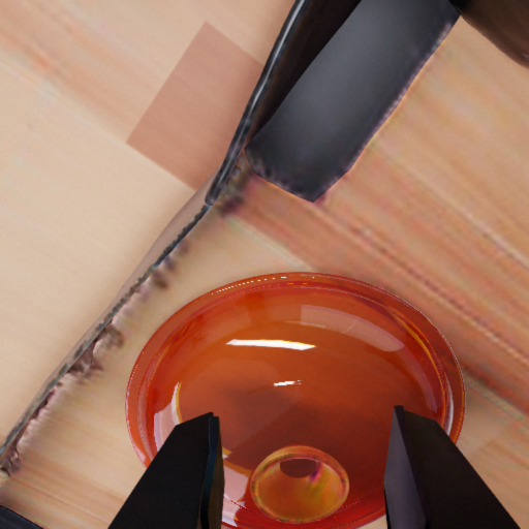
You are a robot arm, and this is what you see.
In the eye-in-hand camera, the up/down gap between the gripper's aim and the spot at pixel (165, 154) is 0.065 metres up.
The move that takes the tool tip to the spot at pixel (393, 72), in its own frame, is 0.016 metres to the right, 0.081 metres up and 0.019 metres forward.
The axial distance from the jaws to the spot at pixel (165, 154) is 0.020 metres.
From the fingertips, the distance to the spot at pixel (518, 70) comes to 0.092 metres.
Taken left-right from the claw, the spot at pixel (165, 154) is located 0.029 metres to the left.
